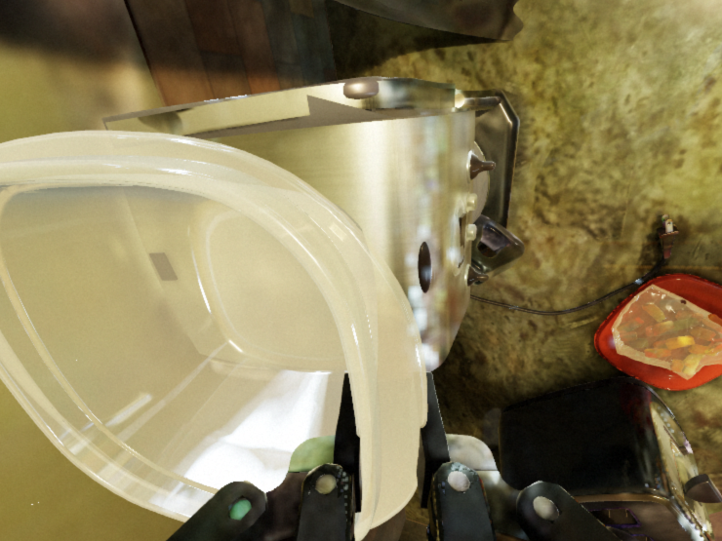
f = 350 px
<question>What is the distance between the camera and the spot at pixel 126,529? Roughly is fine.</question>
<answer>approx. 26 cm</answer>
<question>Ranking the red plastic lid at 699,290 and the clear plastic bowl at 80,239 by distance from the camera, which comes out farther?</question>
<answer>the red plastic lid</answer>
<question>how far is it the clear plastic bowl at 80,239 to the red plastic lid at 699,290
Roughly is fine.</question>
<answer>approx. 59 cm</answer>
